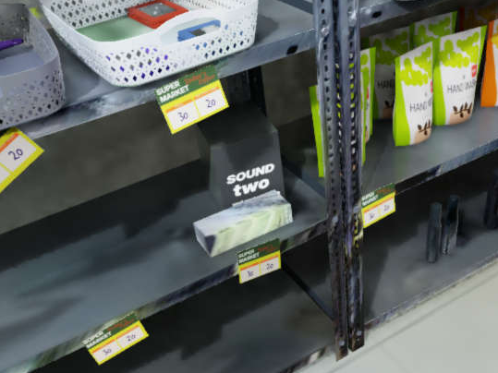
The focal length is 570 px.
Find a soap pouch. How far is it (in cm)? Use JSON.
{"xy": [455, 67], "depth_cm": 129.1}
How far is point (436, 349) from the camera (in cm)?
143.2
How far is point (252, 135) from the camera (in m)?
1.092
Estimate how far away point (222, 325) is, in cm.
146.1
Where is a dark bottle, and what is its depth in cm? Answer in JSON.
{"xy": [434, 234], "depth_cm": 150.0}
